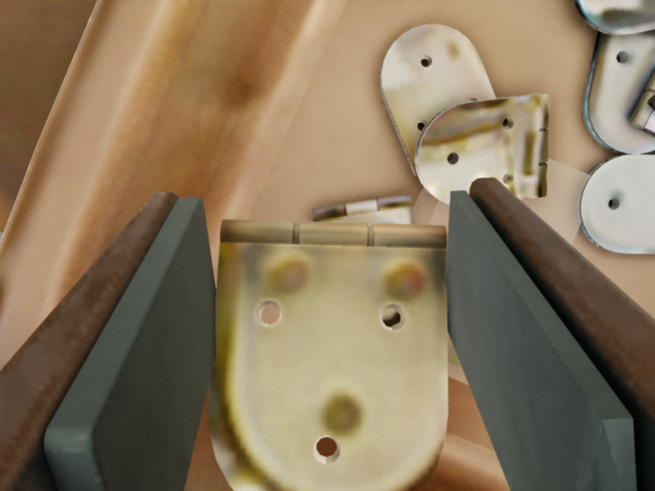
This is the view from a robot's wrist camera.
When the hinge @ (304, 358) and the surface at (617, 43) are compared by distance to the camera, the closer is the hinge @ (304, 358).
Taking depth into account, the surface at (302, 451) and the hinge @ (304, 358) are 1.2 centimeters apart.
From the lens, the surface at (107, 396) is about 3.8 centimeters away.
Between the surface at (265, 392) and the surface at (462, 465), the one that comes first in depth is the surface at (265, 392).
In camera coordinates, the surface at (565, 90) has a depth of 18.3 centimeters.
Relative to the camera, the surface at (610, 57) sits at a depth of 17.6 centimeters.
